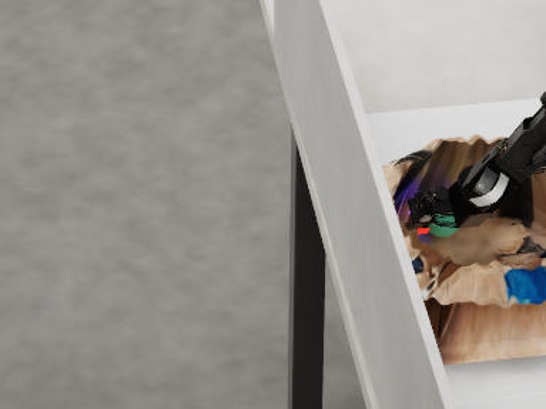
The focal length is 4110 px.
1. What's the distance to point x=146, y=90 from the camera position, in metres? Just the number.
5.92
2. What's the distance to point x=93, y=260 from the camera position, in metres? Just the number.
5.63
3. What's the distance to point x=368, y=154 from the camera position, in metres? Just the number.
4.22
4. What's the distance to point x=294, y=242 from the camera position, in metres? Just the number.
5.10
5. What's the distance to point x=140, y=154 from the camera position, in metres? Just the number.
5.81
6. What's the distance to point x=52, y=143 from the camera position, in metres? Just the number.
5.83
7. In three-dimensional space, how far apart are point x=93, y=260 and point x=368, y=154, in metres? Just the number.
1.46
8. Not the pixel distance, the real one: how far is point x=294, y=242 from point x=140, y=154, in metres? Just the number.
0.75
